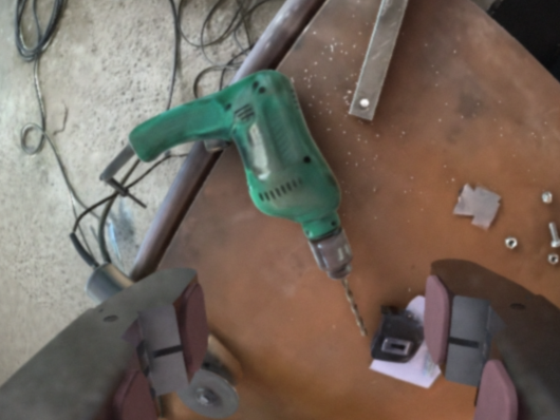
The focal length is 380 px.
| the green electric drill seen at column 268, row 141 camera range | 375 mm |
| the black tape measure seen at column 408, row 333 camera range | 443 mm |
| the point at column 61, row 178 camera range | 1397 mm |
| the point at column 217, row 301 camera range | 522 mm |
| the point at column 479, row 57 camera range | 362 mm |
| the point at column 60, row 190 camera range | 1415 mm |
